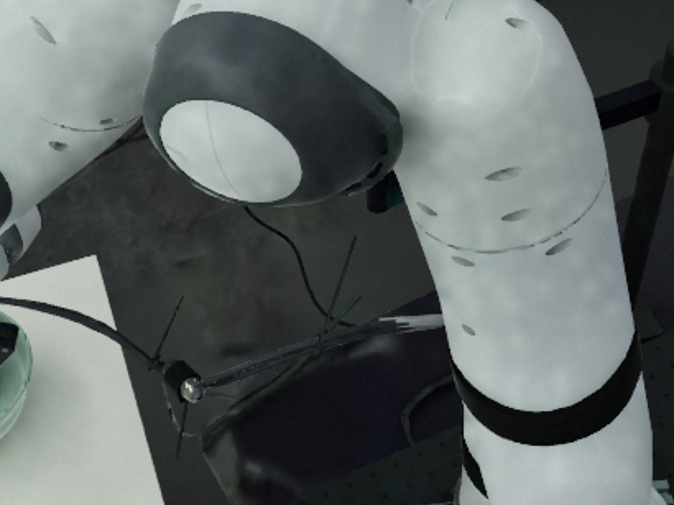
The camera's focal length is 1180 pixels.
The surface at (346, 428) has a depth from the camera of 1.20 m.
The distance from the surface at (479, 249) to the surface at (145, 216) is 1.88 m.
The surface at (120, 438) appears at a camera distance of 1.21 m.
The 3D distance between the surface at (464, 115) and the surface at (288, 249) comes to 1.82 m.
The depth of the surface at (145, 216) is 2.44 m.
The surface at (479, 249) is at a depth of 0.62 m.
